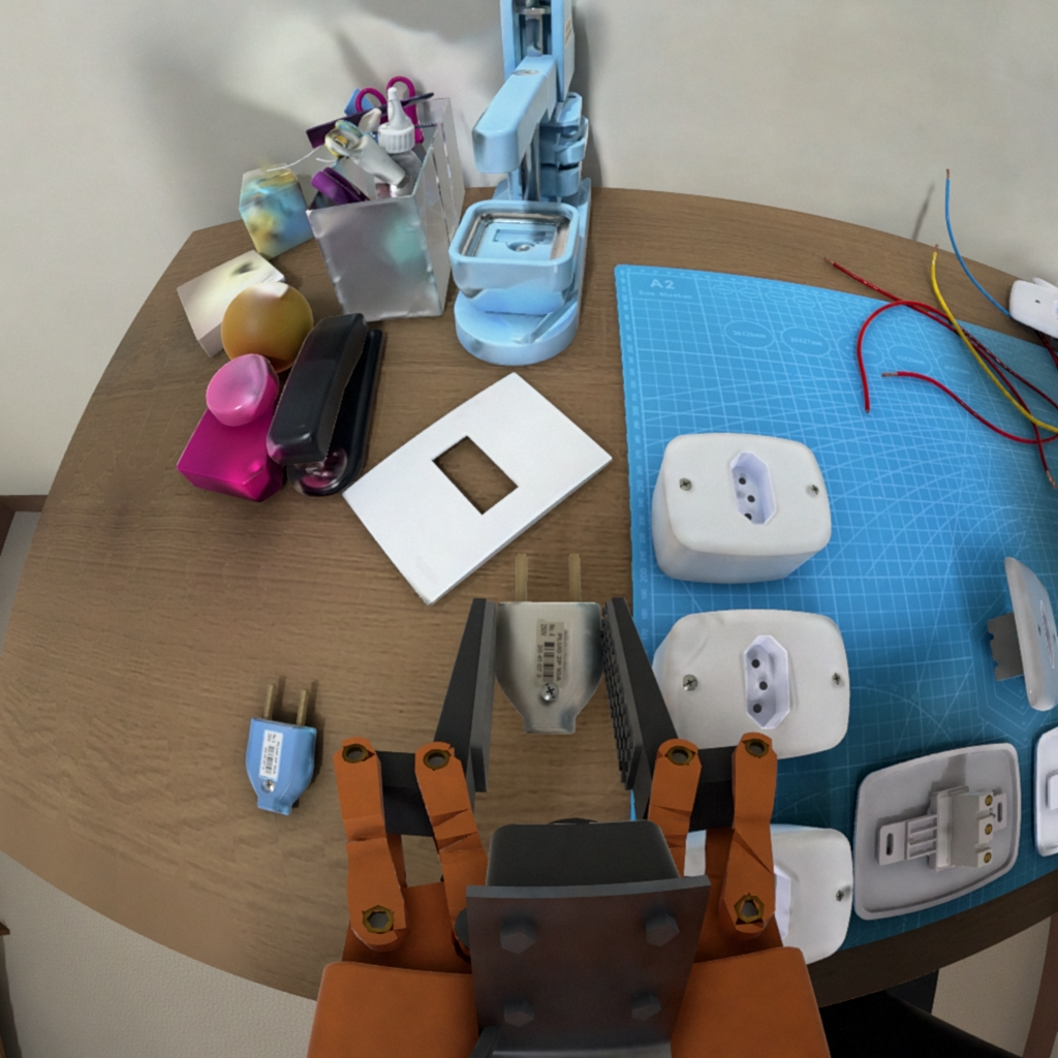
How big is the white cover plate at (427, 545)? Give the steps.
Real span: about 12.5 cm
Edge pixels: (384, 551), (559, 411)
Apparent span = sqrt((559 - 384)^2 + (551 - 411)^2) = 224 px
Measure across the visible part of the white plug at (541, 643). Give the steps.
Real span: about 3.5 cm
Edge pixels: (496, 643), (601, 644)
Apparent span = sqrt((601 - 496)^2 + (644 - 643)^2) = 105 px
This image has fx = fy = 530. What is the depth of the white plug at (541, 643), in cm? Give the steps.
Depth = focal length * real span / apparent span = 530 * 3.5 / 105 = 17.7 cm
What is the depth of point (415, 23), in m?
0.28
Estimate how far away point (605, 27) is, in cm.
27.8
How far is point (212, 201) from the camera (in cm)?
41.7
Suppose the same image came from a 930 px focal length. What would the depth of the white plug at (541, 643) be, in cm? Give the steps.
Depth = focal length * real span / apparent span = 930 * 3.5 / 105 = 31.0 cm
